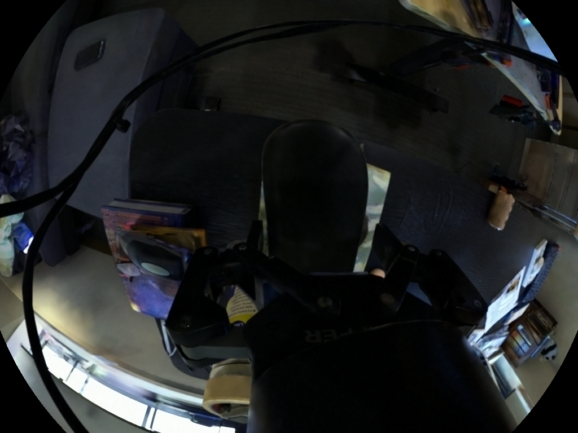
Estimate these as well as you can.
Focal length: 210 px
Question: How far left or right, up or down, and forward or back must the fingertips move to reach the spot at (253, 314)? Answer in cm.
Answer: 7.0 centimetres left, 14.1 centimetres down and 2.9 centimetres forward to get there.

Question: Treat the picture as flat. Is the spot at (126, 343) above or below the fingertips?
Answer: The spot at (126, 343) appears below the fingertips in the picture.

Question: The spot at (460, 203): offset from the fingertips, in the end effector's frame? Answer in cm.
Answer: Using the gripper's own axes, the move from the fingertips to the spot at (460, 203) is 31.6 centimetres right, 3.0 centimetres down and 15.1 centimetres forward.

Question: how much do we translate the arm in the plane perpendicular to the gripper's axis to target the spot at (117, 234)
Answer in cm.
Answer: Roughly 30.3 centimetres left and 5.8 centimetres down.

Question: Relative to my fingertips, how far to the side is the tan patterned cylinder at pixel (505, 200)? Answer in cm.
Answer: It comes to 43.5 centimetres right.

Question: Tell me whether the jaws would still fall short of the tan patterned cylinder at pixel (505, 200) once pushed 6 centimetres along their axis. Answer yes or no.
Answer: Yes.

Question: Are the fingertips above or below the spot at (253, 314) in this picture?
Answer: In the picture, the fingertips are above the spot at (253, 314).

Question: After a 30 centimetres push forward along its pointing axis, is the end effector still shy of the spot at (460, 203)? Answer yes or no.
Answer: No.

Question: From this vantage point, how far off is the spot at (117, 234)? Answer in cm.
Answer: Close to 27.1 centimetres.

